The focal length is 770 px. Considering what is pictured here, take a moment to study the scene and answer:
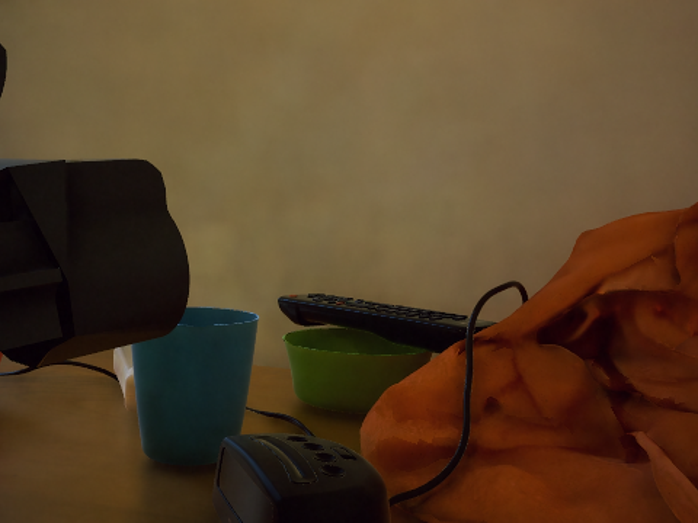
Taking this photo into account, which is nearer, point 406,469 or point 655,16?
point 406,469

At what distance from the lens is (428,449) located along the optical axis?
0.41 meters

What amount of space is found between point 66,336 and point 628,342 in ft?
1.05

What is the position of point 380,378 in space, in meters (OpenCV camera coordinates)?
(0.022, 0.084, 0.550)

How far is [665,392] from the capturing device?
0.40 metres

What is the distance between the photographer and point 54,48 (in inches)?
30.77

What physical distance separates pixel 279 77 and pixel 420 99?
0.14m

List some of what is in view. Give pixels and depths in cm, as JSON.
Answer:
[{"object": "black remote", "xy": [370, 313], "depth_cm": 59.2}, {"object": "black power cord", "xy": [515, 284], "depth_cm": 48.1}]

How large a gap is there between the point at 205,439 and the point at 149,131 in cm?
41.7

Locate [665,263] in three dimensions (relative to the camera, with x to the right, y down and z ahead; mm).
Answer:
(176, 1, 429)

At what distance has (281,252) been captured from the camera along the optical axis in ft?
2.40

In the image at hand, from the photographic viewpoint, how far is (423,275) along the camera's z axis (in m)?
0.70

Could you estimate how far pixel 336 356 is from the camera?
0.55 m

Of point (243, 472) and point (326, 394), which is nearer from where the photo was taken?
point (243, 472)

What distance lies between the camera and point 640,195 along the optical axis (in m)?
0.65

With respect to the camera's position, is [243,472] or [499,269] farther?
[499,269]

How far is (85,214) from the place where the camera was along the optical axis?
258mm

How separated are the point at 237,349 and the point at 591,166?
37.3 centimetres
